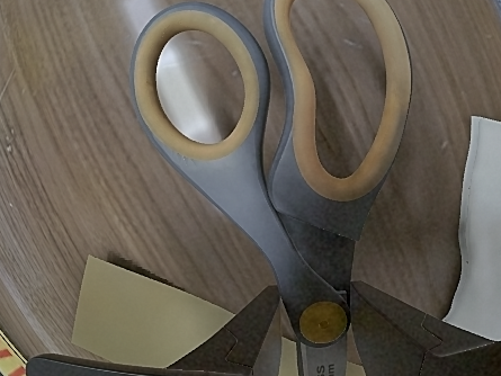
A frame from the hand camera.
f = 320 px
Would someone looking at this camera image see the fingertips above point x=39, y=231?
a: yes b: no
b
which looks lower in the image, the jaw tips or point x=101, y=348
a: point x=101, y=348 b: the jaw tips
a
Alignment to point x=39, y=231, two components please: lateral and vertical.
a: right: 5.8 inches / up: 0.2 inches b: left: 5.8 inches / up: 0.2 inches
b
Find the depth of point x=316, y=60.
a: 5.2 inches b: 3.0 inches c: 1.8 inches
a
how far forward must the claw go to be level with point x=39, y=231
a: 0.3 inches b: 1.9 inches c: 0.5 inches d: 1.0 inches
b
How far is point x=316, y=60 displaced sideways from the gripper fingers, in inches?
right: 0.3 inches
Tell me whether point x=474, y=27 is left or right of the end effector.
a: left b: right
b
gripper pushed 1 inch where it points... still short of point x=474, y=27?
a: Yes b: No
a
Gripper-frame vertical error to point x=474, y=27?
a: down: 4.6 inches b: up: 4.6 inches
b
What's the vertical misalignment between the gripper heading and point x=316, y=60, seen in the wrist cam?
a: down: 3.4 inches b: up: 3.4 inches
b
